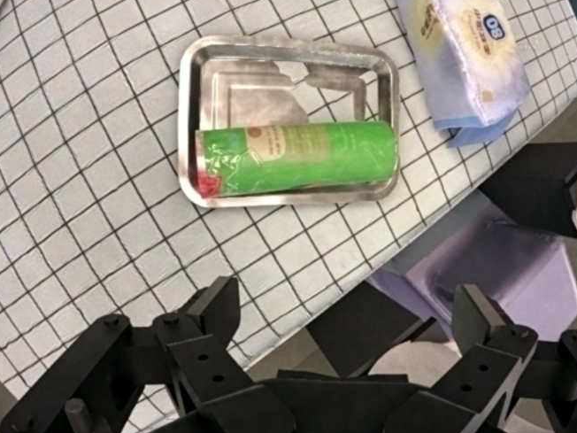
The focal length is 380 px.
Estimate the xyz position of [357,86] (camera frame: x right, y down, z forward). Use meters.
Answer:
(0.079, -0.155, 0.427)

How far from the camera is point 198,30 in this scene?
382 millimetres

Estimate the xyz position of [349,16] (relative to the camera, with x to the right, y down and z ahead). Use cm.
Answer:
(6.8, -24.5, 41.5)

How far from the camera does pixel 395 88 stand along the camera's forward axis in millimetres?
421

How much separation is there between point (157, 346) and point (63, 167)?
35.4 centimetres

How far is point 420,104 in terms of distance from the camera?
0.45 metres

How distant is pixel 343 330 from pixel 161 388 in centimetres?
29.7

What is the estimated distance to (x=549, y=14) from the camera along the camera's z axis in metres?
0.48

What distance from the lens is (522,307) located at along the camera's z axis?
1.636 ft

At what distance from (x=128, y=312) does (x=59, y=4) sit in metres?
0.36

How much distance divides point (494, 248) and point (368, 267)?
0.970 ft

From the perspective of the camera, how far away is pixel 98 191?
0.38 metres

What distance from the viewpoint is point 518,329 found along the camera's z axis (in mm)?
89

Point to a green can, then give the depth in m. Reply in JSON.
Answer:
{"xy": [233, 170], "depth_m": 0.345}

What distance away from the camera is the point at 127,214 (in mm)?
393

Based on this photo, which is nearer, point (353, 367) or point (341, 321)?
point (353, 367)

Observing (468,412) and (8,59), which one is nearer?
(468,412)

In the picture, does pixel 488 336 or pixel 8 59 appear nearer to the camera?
pixel 488 336
